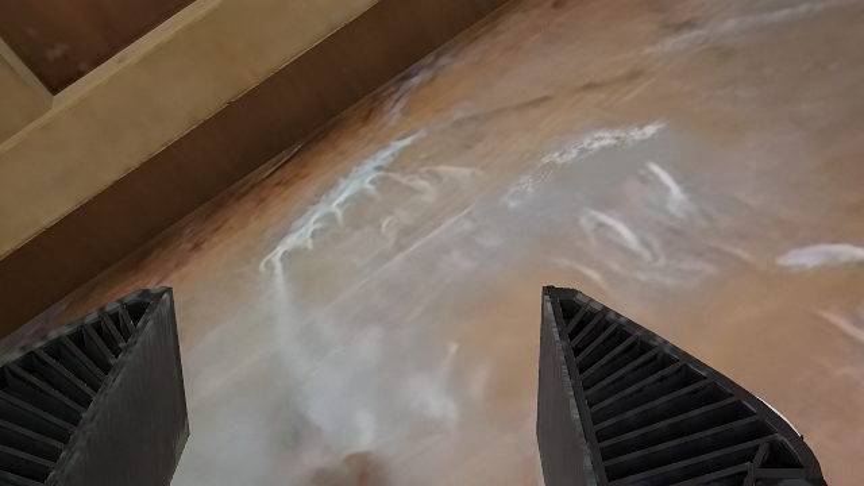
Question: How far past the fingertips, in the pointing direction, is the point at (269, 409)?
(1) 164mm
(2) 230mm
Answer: (1) 164mm

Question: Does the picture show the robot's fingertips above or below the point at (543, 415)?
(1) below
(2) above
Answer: (2) above

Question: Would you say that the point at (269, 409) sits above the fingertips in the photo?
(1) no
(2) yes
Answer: (1) no

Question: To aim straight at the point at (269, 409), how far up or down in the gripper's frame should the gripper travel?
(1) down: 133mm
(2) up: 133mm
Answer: (1) down: 133mm

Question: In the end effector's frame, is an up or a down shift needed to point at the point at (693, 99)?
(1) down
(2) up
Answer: (1) down

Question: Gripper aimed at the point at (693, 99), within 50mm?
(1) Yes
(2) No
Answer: (2) No

